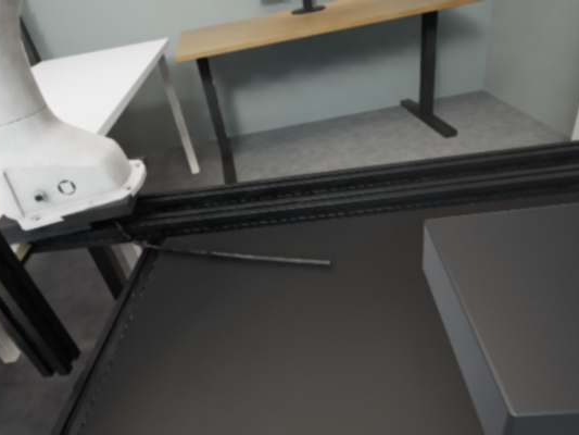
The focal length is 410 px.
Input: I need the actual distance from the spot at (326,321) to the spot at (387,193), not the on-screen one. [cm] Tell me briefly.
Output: The direct distance between the spot at (326,321) and the spot at (387,193) works out to 24.4cm.
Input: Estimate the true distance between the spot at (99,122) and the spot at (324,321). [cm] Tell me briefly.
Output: The distance from the spot at (99,122) to the spot at (324,321) is 92.0cm.
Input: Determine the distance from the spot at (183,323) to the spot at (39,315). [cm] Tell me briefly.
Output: Measured in 3D, the distance from the spot at (183,323) to the spot at (39,315) is 14.7cm.
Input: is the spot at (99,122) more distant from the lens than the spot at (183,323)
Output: yep
